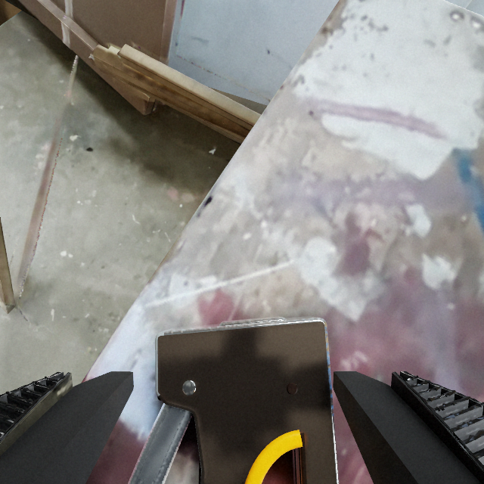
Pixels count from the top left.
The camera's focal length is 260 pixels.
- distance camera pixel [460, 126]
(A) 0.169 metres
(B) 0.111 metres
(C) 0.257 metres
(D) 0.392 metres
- A
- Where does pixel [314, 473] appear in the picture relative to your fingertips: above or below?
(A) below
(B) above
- A
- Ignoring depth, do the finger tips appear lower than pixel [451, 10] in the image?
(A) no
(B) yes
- B
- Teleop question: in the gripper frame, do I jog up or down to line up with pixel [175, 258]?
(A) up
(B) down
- A
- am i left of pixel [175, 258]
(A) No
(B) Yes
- A
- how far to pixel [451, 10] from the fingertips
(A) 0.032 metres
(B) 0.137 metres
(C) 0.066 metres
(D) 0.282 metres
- D
